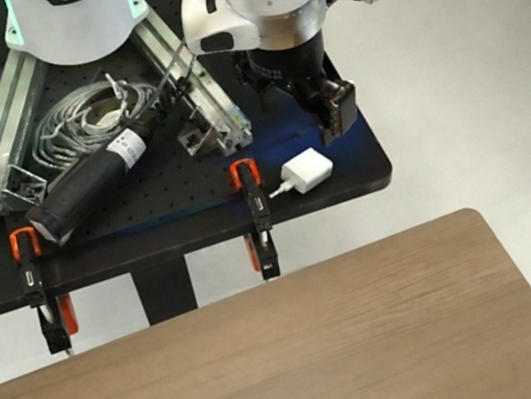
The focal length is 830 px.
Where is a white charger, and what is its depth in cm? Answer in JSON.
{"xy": [297, 173], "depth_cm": 96.7}
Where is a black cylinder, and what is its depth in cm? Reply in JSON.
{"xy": [80, 201], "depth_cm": 92.5}
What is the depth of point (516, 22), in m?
2.192
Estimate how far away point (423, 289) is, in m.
0.911
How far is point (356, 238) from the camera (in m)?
1.802
